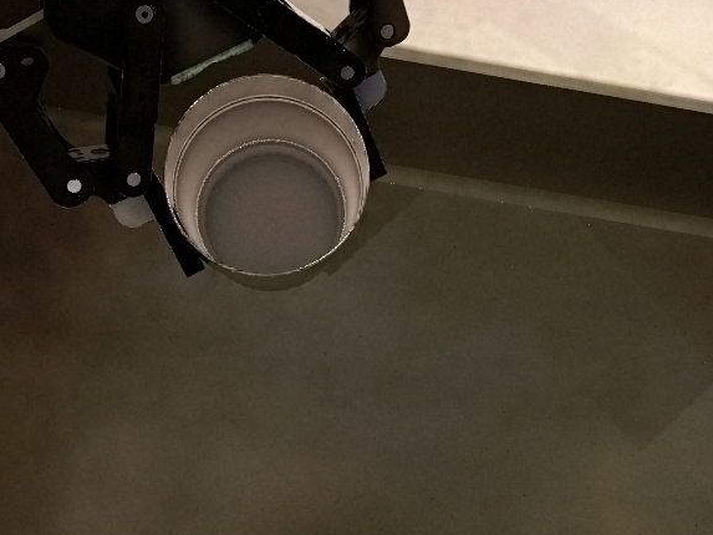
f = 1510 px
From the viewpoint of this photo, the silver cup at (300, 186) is 58.1 cm away.
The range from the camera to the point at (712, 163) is 73.4 cm.
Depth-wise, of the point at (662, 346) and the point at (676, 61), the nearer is the point at (676, 61).
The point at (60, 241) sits 84.3 cm from the camera.
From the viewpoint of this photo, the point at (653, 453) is 85.4 cm away.
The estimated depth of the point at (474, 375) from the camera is 85.1 cm.
